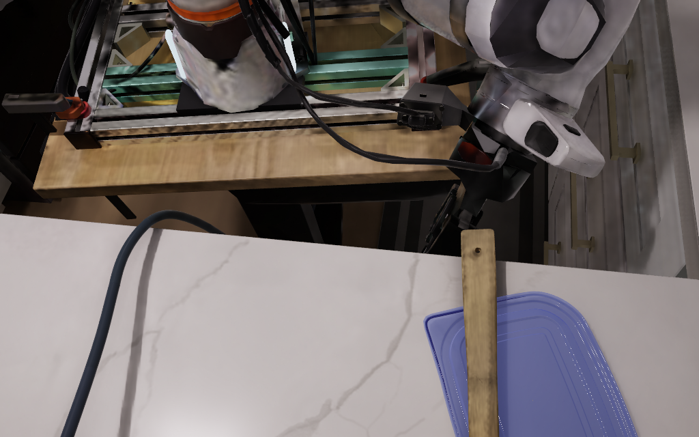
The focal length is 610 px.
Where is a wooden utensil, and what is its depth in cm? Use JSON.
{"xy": [485, 395], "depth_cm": 43.3}
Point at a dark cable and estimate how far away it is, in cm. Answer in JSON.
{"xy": [78, 401], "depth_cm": 42.7}
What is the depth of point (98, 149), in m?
0.863
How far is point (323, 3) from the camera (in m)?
0.902
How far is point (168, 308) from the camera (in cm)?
51.2
